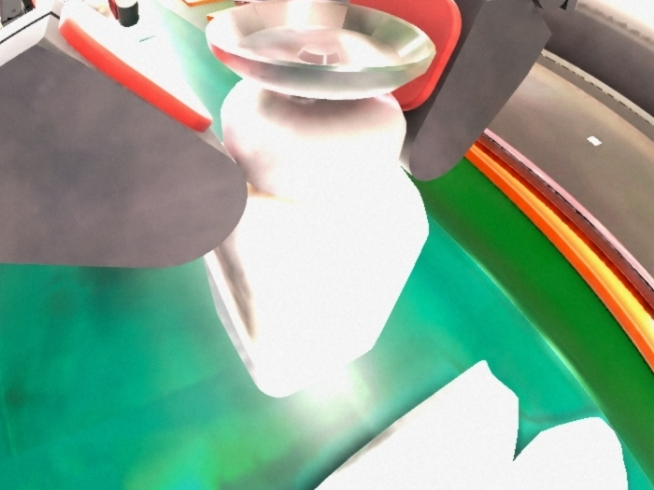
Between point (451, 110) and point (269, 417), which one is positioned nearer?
point (451, 110)

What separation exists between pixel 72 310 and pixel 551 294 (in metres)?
0.303

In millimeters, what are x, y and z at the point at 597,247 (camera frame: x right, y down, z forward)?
(196, 0, 228)

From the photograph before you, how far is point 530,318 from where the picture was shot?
8.05 inches

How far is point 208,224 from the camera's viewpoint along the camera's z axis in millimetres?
64

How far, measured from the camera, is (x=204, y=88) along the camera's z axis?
38.4 centimetres

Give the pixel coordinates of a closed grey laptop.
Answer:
(653,210)

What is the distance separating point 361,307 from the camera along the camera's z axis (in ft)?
0.309

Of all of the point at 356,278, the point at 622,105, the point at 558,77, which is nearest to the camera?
the point at 356,278

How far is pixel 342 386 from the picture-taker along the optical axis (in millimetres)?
176

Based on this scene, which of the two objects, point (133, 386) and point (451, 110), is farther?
point (133, 386)

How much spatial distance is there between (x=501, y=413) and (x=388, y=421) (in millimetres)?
53

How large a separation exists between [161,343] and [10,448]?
0.112 meters

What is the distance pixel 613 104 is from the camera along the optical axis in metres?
0.432

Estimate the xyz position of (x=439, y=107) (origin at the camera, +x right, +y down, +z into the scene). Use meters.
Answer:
(0.025, -0.030, 0.077)

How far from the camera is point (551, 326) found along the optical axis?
0.659 feet

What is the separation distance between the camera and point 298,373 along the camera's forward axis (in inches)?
4.18

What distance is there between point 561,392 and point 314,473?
137mm
